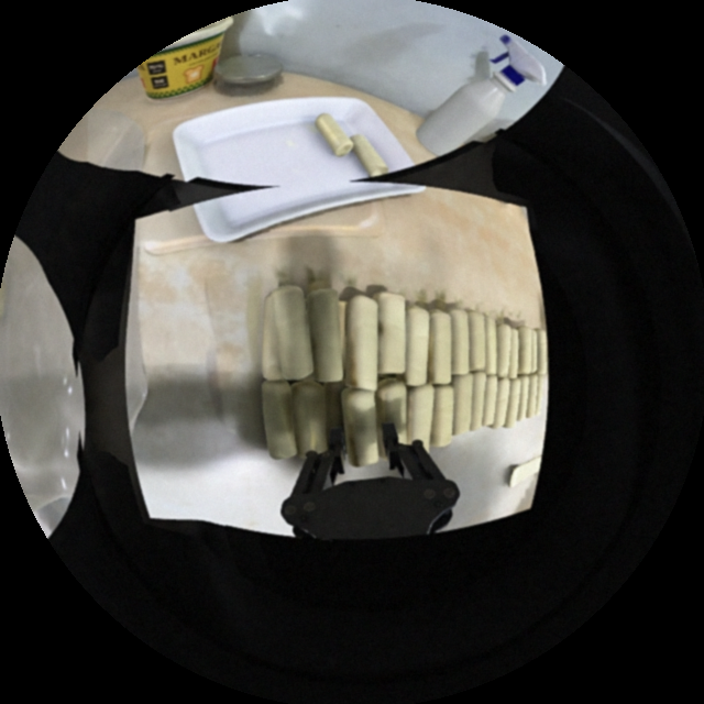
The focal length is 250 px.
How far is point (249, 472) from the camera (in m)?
0.185
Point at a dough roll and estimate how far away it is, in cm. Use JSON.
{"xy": [364, 446], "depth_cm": 17.9}
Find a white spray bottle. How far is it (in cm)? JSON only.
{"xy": [458, 121], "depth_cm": 21.0}
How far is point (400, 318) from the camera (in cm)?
19.0
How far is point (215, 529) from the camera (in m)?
0.016
